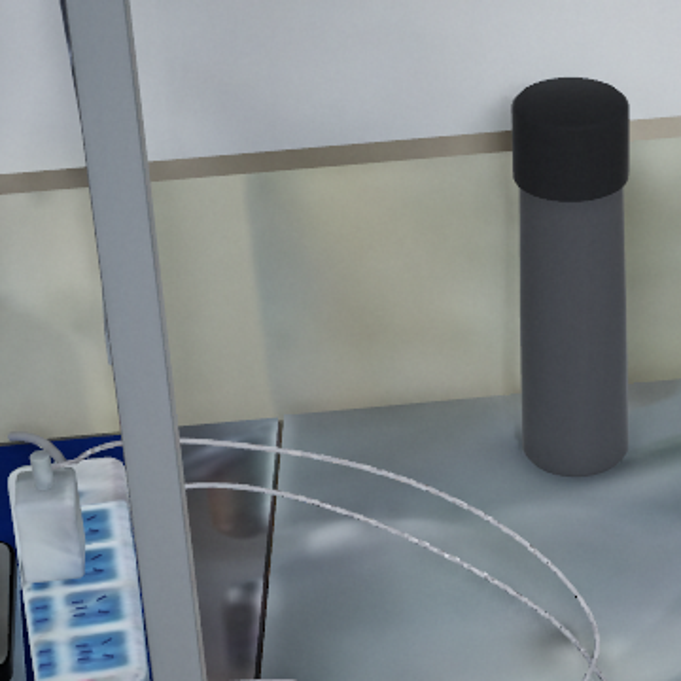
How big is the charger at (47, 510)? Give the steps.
Physical size ≈ 8.5 cm
Edges: (39, 450), (57, 580)
Size in the image = √((57 - 39)² + (580 - 450)²) = 131 px
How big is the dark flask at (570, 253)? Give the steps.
Physical size ≈ 27.8 cm
Edges: (570, 78), (570, 476)
Size in the image = 476 - 78 = 398 px
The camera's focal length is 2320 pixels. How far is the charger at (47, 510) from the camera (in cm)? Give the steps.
Depth = focal length · physical size / size in the image = 2320 · 8.5 / 131 = 150.5 cm
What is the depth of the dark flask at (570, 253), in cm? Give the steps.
Depth = focal length · physical size / size in the image = 2320 · 27.8 / 398 = 162.1 cm
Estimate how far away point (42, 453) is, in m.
1.40
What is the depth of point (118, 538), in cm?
146.7
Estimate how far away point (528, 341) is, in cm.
156.0
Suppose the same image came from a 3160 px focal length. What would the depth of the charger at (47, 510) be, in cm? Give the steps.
Depth = focal length · physical size / size in the image = 3160 · 8.5 / 131 = 205.0 cm
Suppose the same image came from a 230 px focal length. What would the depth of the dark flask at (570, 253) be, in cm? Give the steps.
Depth = focal length · physical size / size in the image = 230 · 27.8 / 398 = 16.1 cm
